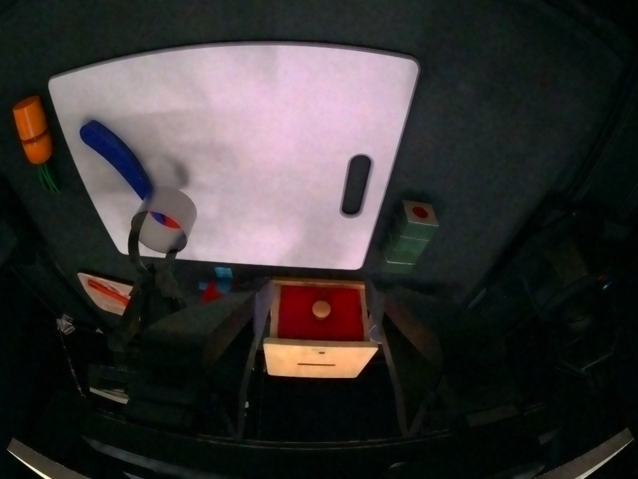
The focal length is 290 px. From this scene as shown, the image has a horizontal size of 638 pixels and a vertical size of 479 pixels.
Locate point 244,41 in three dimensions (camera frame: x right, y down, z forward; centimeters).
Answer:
(-5.8, -15.4, 18.7)

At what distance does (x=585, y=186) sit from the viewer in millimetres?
264

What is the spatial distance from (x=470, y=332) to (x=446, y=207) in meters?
0.282

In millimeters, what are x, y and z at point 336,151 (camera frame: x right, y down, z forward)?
(16, -82, 262)

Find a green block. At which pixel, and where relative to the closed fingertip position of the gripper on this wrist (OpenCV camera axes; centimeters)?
(389, 249), offset (8.2, -0.9, 18.8)

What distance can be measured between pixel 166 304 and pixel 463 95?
307mm

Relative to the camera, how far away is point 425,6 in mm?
165

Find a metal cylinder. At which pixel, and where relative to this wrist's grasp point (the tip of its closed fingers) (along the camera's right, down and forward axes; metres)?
[162, 239], offset (-0.154, -0.020, 0.116)

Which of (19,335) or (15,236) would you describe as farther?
(19,335)

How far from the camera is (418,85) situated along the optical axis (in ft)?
0.712

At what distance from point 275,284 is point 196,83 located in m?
0.290

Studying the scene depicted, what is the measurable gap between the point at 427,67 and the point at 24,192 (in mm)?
555

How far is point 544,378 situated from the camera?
44.3 centimetres

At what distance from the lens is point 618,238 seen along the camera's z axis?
318 millimetres

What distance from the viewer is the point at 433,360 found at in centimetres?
6.9

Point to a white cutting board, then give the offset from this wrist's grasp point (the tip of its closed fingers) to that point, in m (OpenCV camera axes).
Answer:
(257, 184), offset (-0.063, -0.077, 0.145)

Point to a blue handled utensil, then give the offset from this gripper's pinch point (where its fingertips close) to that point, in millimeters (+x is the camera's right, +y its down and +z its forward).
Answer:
(133, 173), offset (-193, -89, 112)

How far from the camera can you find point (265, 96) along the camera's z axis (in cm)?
22.2

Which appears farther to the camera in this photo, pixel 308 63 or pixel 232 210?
pixel 232 210

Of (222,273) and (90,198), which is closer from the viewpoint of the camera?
(90,198)

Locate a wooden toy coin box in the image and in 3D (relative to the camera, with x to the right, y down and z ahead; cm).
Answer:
[328,332], at (1.2, 12.3, 37.5)

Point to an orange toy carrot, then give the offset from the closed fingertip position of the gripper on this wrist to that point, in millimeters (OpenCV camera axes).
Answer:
(36, 154), offset (-316, -115, 63)

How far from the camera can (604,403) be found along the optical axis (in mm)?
180
